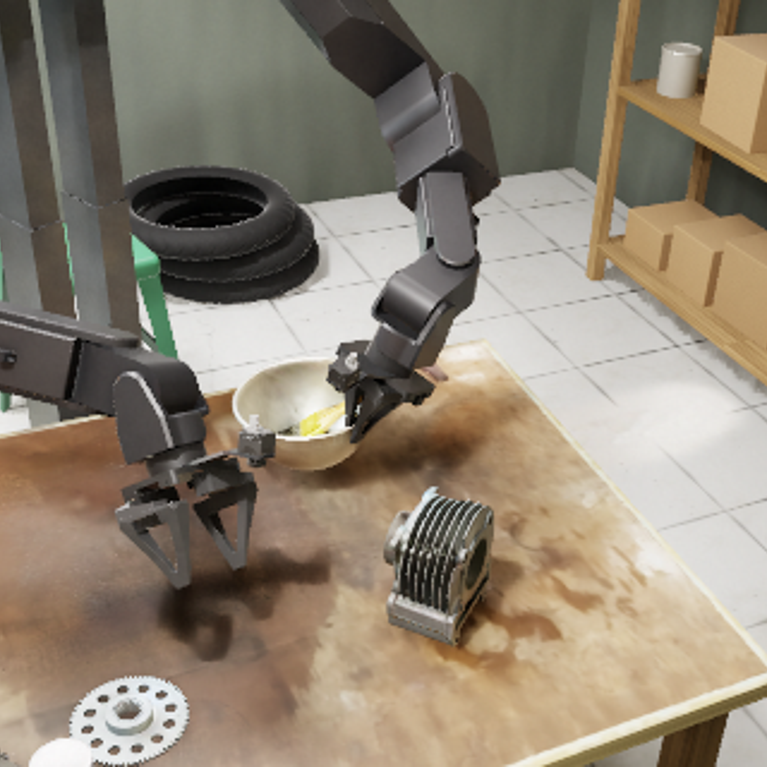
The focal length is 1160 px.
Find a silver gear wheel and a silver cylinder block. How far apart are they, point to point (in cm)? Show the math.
Silver gear wheel: at (152, 720), depth: about 106.8 cm
Silver cylinder block: at (420, 550), depth: about 114.9 cm
Offset in the image plane: about 28.3 cm
Depth offset = 114.9 - 106.8 = 8.1 cm
Distance = sqrt(offset in the image plane^2 + depth offset^2) = sqrt(28.3^2 + 8.1^2) = 29.4 cm
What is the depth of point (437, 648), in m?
1.17
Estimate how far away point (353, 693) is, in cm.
111.5
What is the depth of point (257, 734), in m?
1.07
